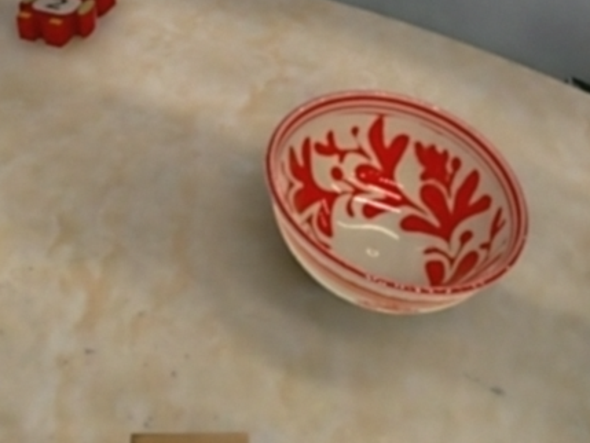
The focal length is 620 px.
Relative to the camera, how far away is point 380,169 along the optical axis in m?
0.31

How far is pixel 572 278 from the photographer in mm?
326

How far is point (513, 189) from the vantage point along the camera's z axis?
10.72 inches

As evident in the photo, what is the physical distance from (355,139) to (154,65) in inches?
6.06

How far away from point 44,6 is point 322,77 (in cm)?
19.5

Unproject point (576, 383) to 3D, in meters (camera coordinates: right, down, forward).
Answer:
(0.142, 0.076, 0.282)

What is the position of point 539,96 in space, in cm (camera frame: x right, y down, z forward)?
(18.4, -9.1, 43.7)

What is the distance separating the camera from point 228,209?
1.030ft

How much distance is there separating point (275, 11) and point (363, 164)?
0.637ft

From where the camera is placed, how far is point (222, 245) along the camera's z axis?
29.8 centimetres

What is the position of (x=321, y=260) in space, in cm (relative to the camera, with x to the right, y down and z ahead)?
(1.0, 1.4, 23.2)

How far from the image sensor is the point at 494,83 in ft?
1.43

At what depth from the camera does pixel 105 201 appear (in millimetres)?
304

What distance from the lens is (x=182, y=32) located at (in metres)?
0.41

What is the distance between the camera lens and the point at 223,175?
1.080 feet
